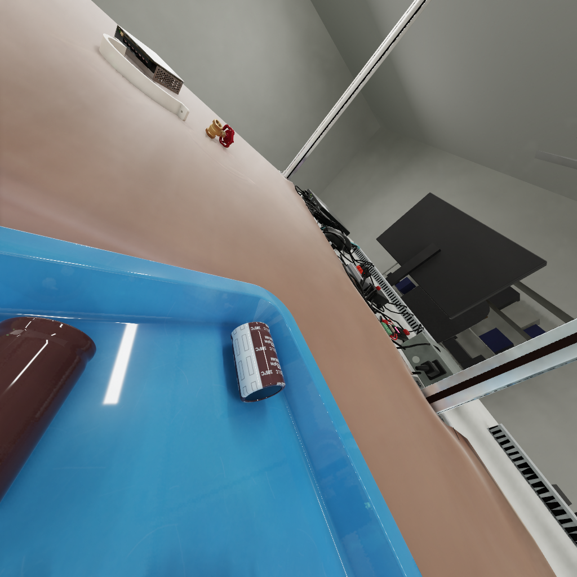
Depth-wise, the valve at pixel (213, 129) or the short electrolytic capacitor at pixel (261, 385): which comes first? The short electrolytic capacitor
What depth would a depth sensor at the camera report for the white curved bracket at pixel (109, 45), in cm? 38.9 centimetres
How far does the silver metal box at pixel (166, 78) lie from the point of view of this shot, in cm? 56.8 centimetres
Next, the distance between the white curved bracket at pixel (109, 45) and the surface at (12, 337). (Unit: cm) 61.3 centimetres
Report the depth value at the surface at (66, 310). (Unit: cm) 10.2 centimetres
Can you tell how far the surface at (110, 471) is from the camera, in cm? 8.1 centimetres
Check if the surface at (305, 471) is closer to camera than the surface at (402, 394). Yes
